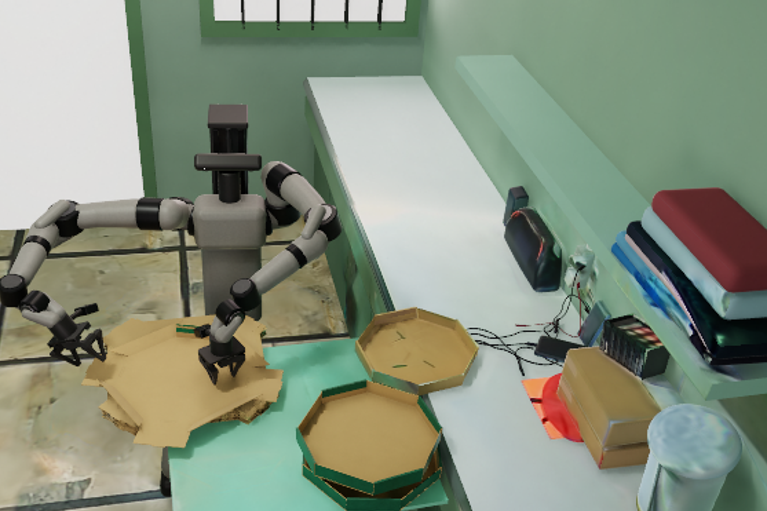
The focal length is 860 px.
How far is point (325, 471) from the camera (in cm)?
192.1
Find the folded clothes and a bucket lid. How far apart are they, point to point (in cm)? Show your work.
Folded clothes: at (694, 255), depth ≈ 166.7 cm
Bucket lid: at (682, 435), depth ≈ 183.2 cm
Gap in the image plane ≈ 38.1 cm
Depth gap = 183.2 − 166.7 = 16.5 cm
Distance = √(gap in the image plane² + depth gap²) = √(38.1² + 16.5²) = 41.5 cm
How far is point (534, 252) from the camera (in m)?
2.648
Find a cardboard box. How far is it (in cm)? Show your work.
Position in the image: (598, 394)
Edges: (586, 347), (639, 441)
Span in the image = √((639 − 586)² + (441 − 347)²) = 108 px
Real span ≈ 28.0 cm
Distance = focal length × real span / span in the image = 860 × 28.0 / 108 = 223.0 cm
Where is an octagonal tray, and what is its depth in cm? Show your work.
Position in the image: (376, 452)
Edges: (305, 415), (432, 457)
Span in the image = √((432 − 305)² + (457 − 415)²) = 134 px
Real span ≈ 32.6 cm
Distance = focal length × real span / span in the image = 860 × 32.6 / 134 = 209.2 cm
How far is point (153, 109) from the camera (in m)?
3.855
